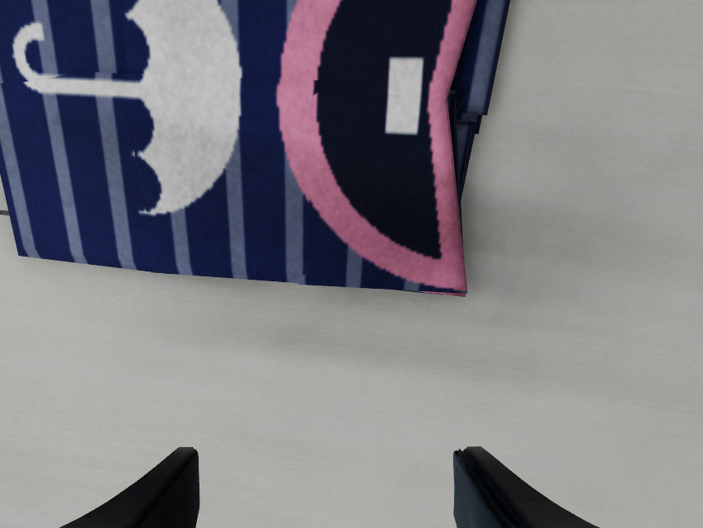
Of the two, pixel [213, 496] and pixel [606, 175], which one is farther back?
pixel [213, 496]
Depth estimate for pixel [545, 260], please. Write numbers in words.
twenty-four centimetres
Has pixel [95, 185] got more than 30 centimetres of space between it and the camera? Reply YES or NO.
NO
At what distance from the camera does pixel [431, 128] appear? Write numbers in words.
nineteen centimetres
